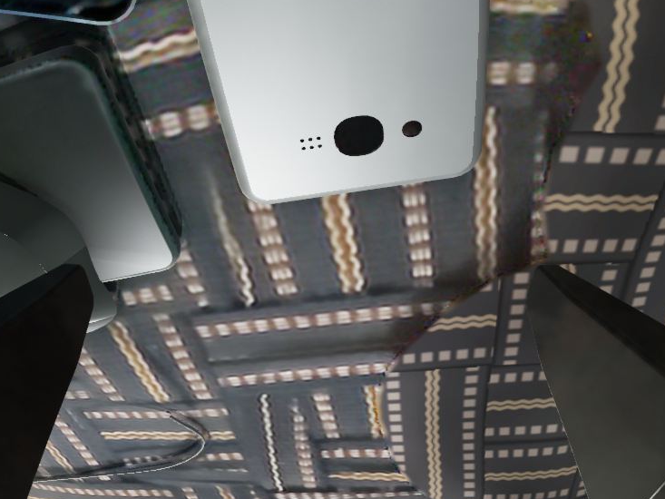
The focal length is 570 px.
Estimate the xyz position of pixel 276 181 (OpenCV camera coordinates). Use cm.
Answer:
(-1.6, -2.0, 16.5)

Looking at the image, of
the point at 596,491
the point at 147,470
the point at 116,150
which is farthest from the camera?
the point at 147,470

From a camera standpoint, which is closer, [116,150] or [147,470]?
[116,150]

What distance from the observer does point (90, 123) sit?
0.477 feet

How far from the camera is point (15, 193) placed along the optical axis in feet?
0.51

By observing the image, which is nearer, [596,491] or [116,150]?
[596,491]

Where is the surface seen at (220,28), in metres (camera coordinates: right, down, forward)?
(-0.027, -0.052, 0.127)

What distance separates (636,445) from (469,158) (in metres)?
0.11

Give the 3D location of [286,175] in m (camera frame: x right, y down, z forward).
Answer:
(-0.013, -0.021, 0.164)

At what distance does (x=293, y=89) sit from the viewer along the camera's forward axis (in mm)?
143

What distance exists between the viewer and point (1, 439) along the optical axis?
7.5 centimetres

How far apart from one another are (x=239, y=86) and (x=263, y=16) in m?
0.02

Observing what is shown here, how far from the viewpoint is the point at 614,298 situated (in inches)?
3.43

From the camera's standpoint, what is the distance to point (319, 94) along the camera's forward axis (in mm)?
145

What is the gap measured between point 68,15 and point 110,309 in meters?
0.11

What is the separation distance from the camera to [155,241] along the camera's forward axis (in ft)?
0.59

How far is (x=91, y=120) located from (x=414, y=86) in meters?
0.09

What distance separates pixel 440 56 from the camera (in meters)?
0.14

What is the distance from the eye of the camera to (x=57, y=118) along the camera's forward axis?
14.2 centimetres

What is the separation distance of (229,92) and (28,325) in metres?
0.08

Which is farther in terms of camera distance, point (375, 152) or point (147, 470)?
point (147, 470)

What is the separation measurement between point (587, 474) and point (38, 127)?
0.15m

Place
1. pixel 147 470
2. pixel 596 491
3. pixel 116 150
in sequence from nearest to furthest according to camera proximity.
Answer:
1. pixel 596 491
2. pixel 116 150
3. pixel 147 470
